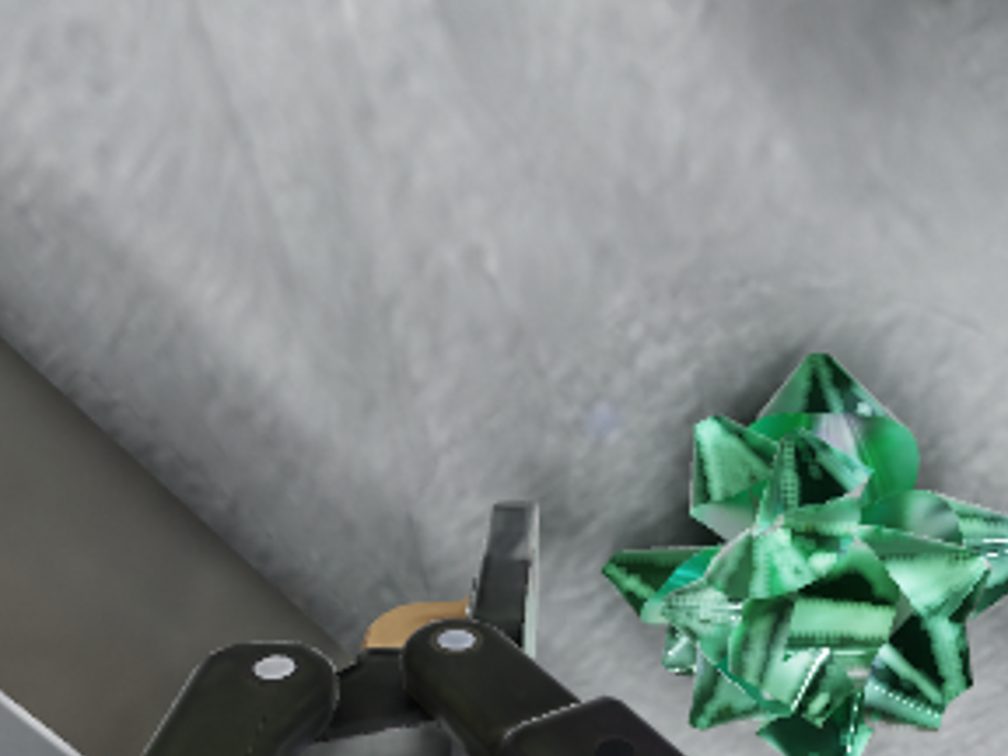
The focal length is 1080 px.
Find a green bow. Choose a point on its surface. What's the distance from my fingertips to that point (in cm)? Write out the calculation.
Where the fingertips would meet: pixel (775, 542), depth ≈ 17.4 cm
Green bow: pixel (834, 477), depth ≈ 15.7 cm
Ahead = object depth - fingertip depth = 15.7 - 17.4 = -1.7 cm
Right of the fingertips ≈ 0.6 cm
Down from the fingertips ≈ -1.0 cm
Total distance = sqrt(ahead^2 + right^2 + down^2) = sqrt((-1.7)^2 + 0.6^2 + (-1.0)^2) = 2.1 cm
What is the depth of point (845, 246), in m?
0.162
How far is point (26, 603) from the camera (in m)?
0.134
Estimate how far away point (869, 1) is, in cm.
14.7
